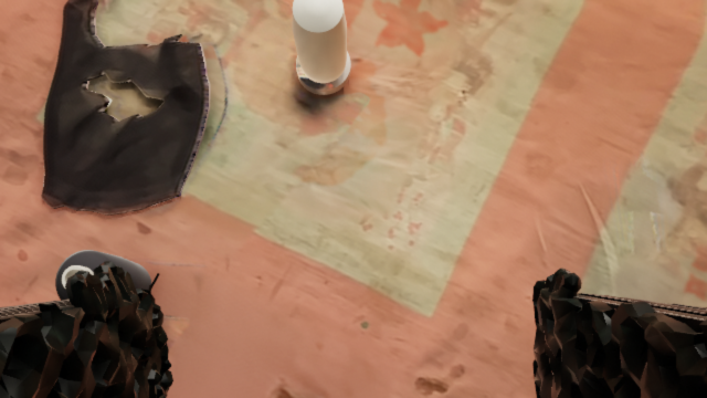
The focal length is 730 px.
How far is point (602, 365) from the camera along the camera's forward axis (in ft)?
0.20

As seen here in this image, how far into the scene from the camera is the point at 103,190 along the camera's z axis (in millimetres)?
379

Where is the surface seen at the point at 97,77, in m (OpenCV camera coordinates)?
(-0.137, -0.065, 0.388)

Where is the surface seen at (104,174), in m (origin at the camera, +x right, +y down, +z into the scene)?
(-0.130, -0.013, 0.380)

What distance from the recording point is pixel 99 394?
6.4 cm

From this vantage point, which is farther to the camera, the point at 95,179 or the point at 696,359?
the point at 95,179

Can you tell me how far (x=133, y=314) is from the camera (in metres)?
0.07

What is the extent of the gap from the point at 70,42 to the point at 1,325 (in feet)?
1.24

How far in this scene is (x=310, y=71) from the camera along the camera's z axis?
36.1 centimetres

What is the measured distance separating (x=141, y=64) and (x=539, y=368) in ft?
1.15

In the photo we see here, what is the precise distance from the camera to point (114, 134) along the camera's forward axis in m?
0.38

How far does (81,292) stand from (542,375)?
0.05 metres

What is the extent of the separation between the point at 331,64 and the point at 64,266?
152mm

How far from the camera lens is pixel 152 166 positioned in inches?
15.01

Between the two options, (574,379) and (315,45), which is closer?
(574,379)

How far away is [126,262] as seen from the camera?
1.082ft

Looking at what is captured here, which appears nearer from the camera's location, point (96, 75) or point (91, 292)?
point (91, 292)
